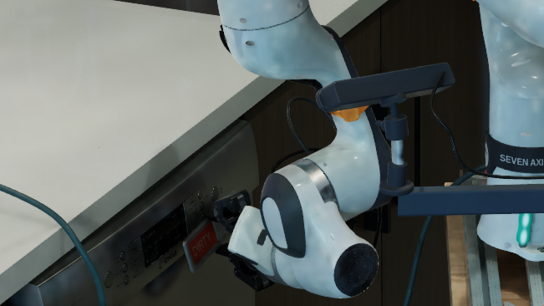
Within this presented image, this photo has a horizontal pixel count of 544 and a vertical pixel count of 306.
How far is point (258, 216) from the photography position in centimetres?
365.5

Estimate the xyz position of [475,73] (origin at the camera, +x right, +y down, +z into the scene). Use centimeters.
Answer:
(35.0, -13.6, 488.5)

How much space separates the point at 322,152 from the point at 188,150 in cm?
32.1

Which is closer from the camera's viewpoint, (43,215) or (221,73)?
(43,215)

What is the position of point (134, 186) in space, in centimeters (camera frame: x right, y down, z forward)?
(-18.0, 4.3, 373.7)

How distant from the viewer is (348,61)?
354.9 centimetres

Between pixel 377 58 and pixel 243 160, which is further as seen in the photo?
pixel 377 58

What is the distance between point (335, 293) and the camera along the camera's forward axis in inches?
140.57

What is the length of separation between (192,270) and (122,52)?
474mm

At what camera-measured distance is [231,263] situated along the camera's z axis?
12.608 ft

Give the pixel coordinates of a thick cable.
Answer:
(411, 280)

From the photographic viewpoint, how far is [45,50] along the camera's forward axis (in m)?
4.153

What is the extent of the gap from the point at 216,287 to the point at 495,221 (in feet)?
1.628

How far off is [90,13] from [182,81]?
1.063 ft

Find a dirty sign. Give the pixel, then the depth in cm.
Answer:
[199,242], 382.0 cm

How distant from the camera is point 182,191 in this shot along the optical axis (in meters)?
3.824

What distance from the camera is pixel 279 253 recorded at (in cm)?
364.2

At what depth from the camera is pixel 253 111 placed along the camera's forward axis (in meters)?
4.071
